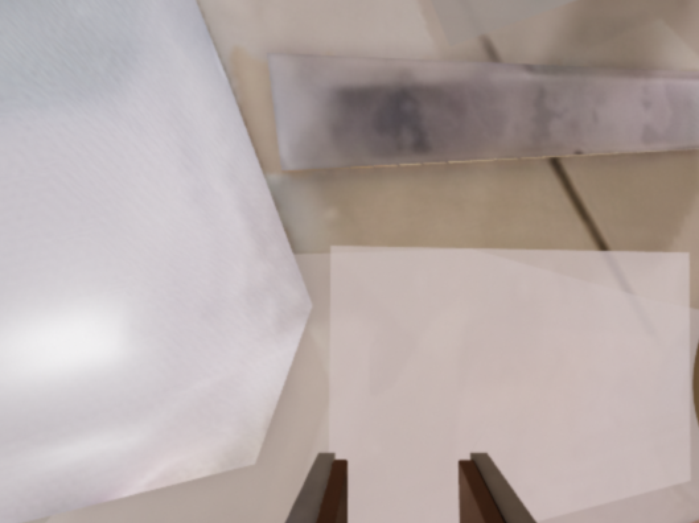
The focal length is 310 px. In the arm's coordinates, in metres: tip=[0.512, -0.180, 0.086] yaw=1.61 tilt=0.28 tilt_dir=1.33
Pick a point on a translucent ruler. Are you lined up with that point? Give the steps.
Translucent ruler: pixel (612, 119)
Where the gripper would land: (366, 413)
Gap right in the picture: about 0.107 m
Gap up in the picture: about 0.111 m
Picture right, in the arm's axes = (cos(yaw), sin(yaw)) = (cos(1.61), sin(1.61)) = (-0.039, 0.999)
Picture up, in the arm's axes = (-sin(yaw), cos(yaw)) = (-0.999, -0.039)
Move = gap right * picture right + gap up * picture up = 0.107 * (-0.039, 0.999) + 0.111 * (-0.999, -0.039) = (-0.115, 0.103) m
Target = tip + move = (0.512, -0.180) + (-0.115, 0.103) = (0.397, -0.077) m
Distance to move = sqrt((-0.115)^2 + 0.103^2) = 0.154 m
Lined up (within 0.02 m)? 0.154 >= 0.02, so no
